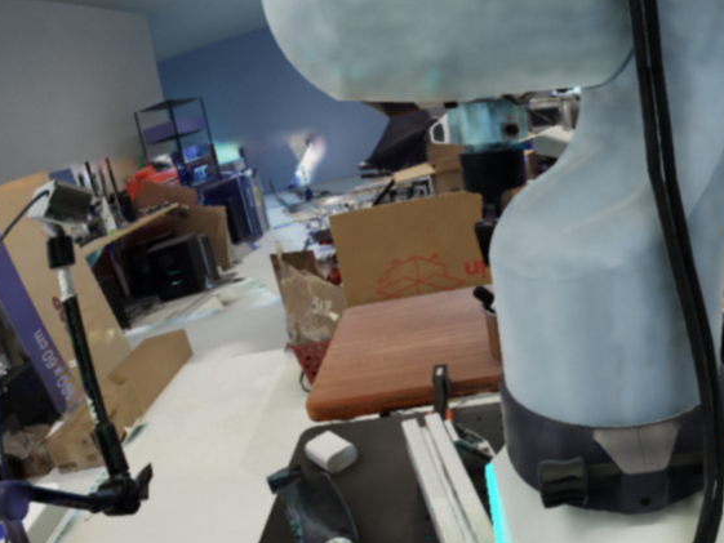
* **depth offset the spot at pixel column 582, row 346 relative to the spot at pixel column 373, row 3 (cm):** 4.4
* **the spot at pixel column 582, row 346 / the spot at pixel column 594, row 466 distance (cm):** 5.1
* **depth reading for the spot at pixel column 631, row 409 (cm):** 22.1
* **camera range to the spot at pixel column 594, row 466 (cm):** 21.8
* **distant one of the spot at pixel column 500, row 311, the spot at pixel column 682, row 296:** spot at pixel column 500, row 311
* **the spot at pixel column 613, row 50 depth value (cm):** 19.8
